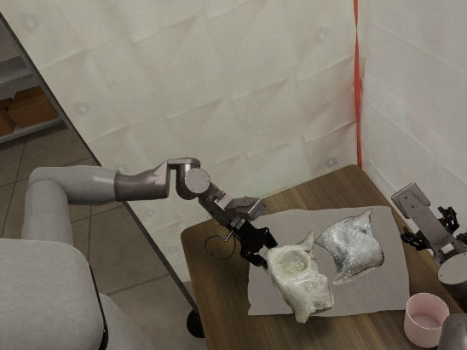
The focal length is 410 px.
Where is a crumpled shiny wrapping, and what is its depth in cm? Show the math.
Position in the image: (293, 262)
Edges: (286, 244), (316, 314)
Size in pixels = √((316 − 286)² + (314 − 244)²) = 76 px
True size ≈ 17.0 cm
Depth = focal length × true size ÷ size in pixels = 410 × 17.0 ÷ 76 = 91.7 cm
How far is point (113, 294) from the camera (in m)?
2.069
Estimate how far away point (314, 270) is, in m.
0.898
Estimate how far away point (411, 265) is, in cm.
101.2
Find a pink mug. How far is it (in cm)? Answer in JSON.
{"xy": [429, 327], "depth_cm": 89.8}
